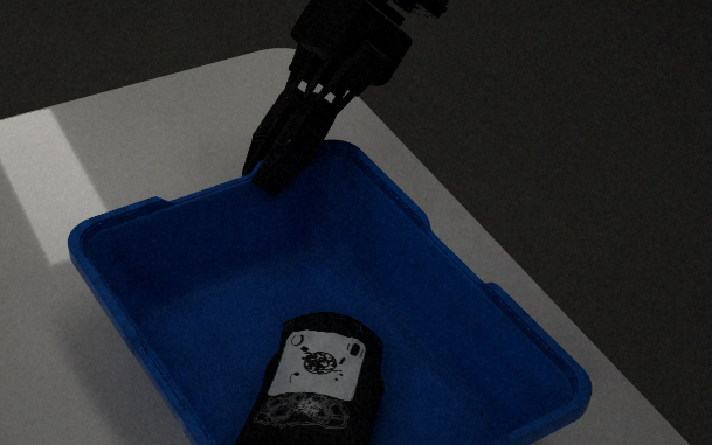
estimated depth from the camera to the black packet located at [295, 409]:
78.8 cm
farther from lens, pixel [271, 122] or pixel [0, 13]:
pixel [0, 13]
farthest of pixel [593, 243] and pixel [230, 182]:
pixel [593, 243]
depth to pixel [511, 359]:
80.4 cm
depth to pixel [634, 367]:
187.3 cm
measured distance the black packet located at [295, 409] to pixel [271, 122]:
24.9 cm
